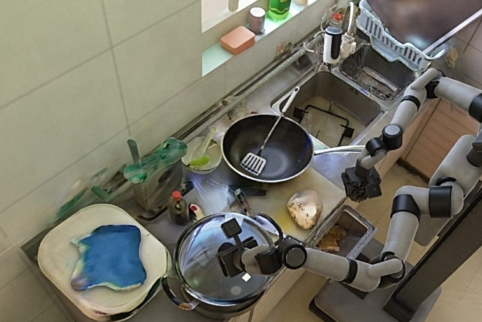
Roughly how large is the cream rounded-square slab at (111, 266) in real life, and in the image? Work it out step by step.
True size ≈ 34.0 cm
Edge pixels: (65, 220), (147, 302)
Apparent size = √((147 − 65)² + (302 − 220)²) = 116 px
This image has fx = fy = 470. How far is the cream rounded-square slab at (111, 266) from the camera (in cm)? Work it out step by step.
Depth = focal length × true size ÷ apparent size = 470 × 34.0 ÷ 116 = 137.8 cm
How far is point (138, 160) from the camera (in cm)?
137.4
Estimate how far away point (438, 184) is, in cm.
139.8
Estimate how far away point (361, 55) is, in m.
2.303
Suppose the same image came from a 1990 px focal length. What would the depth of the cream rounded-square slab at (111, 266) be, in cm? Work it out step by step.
Depth = focal length × true size ÷ apparent size = 1990 × 34.0 ÷ 116 = 583.3 cm
